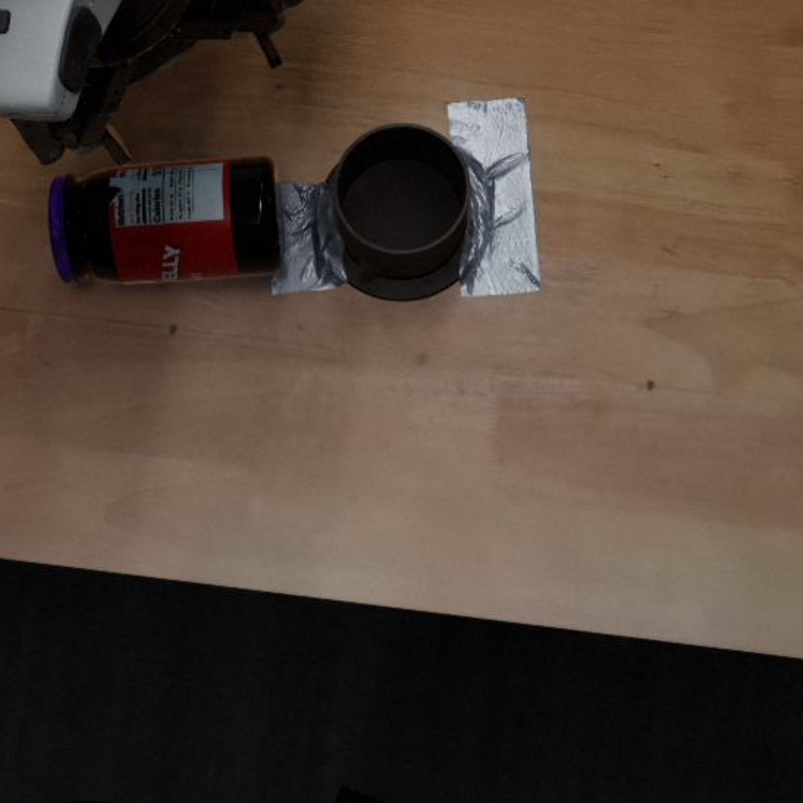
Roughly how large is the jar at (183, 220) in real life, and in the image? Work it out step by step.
Physical size ≈ 12.6 cm
Edges: (66, 229), (283, 213)
Size in pixels = √((283 - 66)² + (229 - 213)²) = 218 px
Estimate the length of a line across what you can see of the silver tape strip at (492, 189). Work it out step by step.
Physical size ≈ 12.5 cm
Edges: (486, 101), (501, 294)
Size in pixels = √((501 - 486)² + (294 - 101)²) = 194 px
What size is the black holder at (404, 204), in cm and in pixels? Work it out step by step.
Physical size ≈ 11.2 cm
Edges: (385, 124), (423, 299)
Size in pixels = √((423 - 385)² + (299 - 124)²) = 179 px
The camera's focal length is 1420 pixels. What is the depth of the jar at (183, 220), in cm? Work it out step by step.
Distance from the camera = focal length × physical size / size in pixels = 1420 × 12.6 / 218 = 82.1 cm
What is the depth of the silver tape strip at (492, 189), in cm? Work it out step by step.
Distance from the camera = focal length × physical size / size in pixels = 1420 × 12.5 / 194 = 91.5 cm
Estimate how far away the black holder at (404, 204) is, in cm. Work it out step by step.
Distance from the camera = focal length × physical size / size in pixels = 1420 × 11.2 / 179 = 88.8 cm
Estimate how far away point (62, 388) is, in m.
0.86
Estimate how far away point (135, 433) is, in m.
0.86
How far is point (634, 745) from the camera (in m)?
1.63
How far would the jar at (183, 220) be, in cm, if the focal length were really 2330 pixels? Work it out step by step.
Distance from the camera = focal length × physical size / size in pixels = 2330 × 12.6 / 218 = 134.7 cm
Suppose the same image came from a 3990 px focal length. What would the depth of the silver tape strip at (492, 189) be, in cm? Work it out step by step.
Distance from the camera = focal length × physical size / size in pixels = 3990 × 12.5 / 194 = 257.1 cm
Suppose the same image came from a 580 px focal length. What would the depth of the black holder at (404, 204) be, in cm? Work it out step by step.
Distance from the camera = focal length × physical size / size in pixels = 580 × 11.2 / 179 = 36.3 cm
